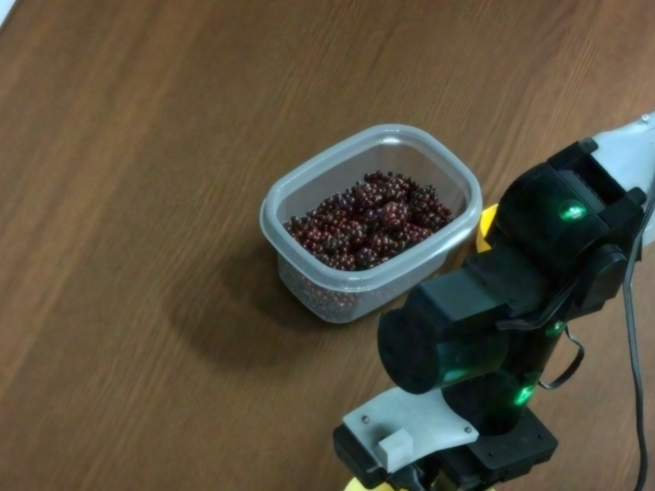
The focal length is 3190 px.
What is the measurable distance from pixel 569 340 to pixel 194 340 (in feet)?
0.922

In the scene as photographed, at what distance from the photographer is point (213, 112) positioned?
8.216 ft

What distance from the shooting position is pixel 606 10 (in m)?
2.622

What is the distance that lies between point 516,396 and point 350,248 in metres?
0.392

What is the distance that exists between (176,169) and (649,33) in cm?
42.3

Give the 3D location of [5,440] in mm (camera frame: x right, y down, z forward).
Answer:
(-230, 140, 2277)

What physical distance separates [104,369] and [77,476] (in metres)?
0.099

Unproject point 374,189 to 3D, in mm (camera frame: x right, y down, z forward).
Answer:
(35, -42, 2409)

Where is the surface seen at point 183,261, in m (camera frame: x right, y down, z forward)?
(-0.108, 0.012, 2.402)

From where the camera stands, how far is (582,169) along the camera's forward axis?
1.996 metres

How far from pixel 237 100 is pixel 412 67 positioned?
0.148 metres

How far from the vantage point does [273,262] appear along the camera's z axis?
241.1 cm

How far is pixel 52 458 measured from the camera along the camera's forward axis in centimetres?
227.1

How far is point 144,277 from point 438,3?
386 millimetres

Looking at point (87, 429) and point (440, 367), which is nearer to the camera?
point (440, 367)

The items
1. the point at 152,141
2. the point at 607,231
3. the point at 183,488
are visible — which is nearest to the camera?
the point at 607,231

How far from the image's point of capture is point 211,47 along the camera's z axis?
2549mm

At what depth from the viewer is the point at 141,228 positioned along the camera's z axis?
2.420m

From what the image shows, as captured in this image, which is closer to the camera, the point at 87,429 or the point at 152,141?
the point at 87,429

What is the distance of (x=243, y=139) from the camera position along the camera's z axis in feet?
8.166

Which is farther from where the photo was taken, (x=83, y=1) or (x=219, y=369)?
(x=83, y=1)

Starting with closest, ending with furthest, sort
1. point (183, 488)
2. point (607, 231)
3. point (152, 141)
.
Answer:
point (607, 231) → point (183, 488) → point (152, 141)

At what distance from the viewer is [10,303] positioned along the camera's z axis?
235.9 cm
